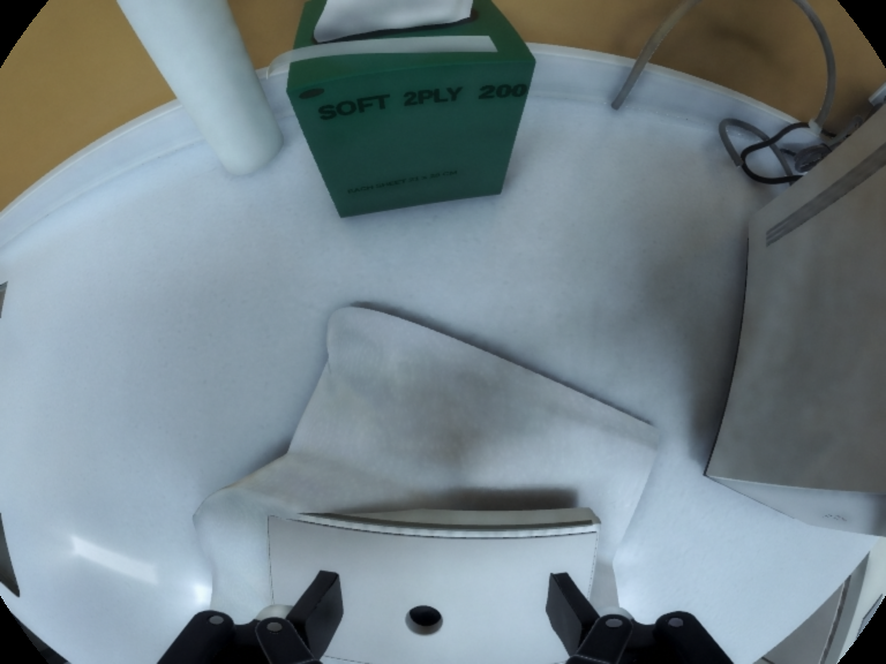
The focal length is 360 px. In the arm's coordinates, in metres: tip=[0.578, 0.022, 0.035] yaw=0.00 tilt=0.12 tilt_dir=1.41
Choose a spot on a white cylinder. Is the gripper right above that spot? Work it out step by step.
White cylinder: pixel (247, 140)
Where the gripper would land: (443, 558)
Gap right in the image: about -0.147 m
Gap up in the image: about 0.263 m
Image right, in the arm's axes = (cos(yaw), sin(yaw)) = (cos(0.00), sin(0.00)) = (1.000, 0.000)
Image up, in the arm's axes = (-sin(yaw), cos(yaw)) = (0.000, 1.000)
Move = gap right * image right + gap up * image up = -0.147 * (1.000, 0.000) + 0.263 * (0.000, 1.000) = (-0.147, 0.263) m
New position = tip + move = (0.578, 0.022) + (-0.147, 0.263) = (0.431, 0.285) m
Distance to move = sqrt((-0.147)^2 + 0.263^2) = 0.301 m
Lined up (within 0.02 m)? 0.301 >= 0.02, so no
